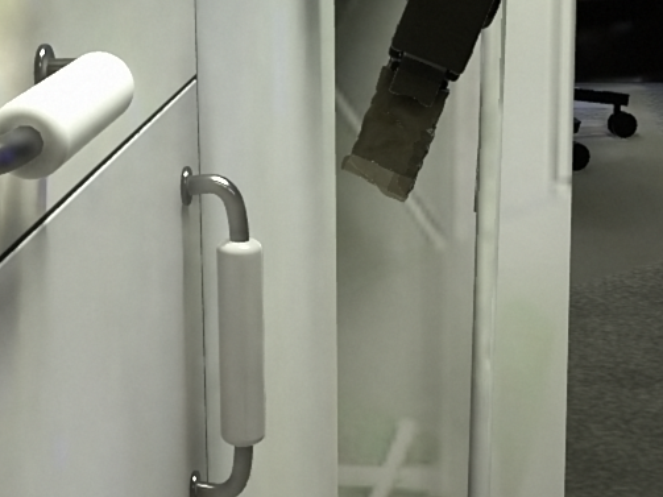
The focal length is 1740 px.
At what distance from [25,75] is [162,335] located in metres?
0.215

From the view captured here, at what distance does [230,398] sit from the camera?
0.708 metres

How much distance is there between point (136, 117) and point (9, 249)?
160 mm

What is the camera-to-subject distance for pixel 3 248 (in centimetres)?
44.2

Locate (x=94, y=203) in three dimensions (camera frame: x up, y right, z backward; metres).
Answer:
(0.014, -0.074, -0.541)

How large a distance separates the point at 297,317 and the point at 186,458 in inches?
15.55

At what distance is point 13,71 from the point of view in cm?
44.8

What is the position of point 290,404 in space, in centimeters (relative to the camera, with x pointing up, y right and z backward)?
(-9.6, -2.5, -107.8)

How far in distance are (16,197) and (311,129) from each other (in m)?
0.726

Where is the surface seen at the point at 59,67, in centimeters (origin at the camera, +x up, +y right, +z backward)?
(4.9, -7.4, -47.1)

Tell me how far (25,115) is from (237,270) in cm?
32.0

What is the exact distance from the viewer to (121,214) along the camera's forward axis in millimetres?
582

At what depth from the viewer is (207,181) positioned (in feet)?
2.268

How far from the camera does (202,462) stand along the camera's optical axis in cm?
75.4

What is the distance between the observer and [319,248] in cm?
123.8

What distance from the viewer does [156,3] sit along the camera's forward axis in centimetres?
63.3

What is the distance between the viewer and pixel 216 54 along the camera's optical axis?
77.2cm
